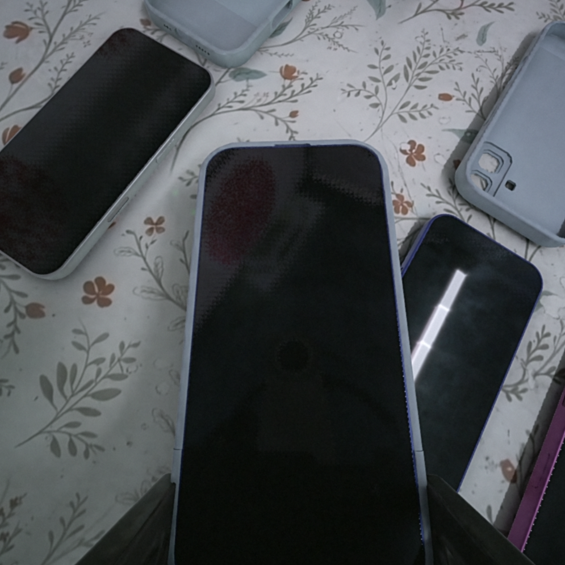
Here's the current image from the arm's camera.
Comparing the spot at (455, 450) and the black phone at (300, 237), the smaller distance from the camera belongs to the black phone at (300, 237).
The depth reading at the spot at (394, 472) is 3.1 inches.
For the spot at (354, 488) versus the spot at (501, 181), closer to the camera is the spot at (354, 488).
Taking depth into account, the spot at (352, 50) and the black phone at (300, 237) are 6.4 inches apart.
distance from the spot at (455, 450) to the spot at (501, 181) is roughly 6.0 inches
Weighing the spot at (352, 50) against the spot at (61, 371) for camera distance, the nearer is the spot at (61, 371).
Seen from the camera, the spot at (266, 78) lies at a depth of 6.7 inches.
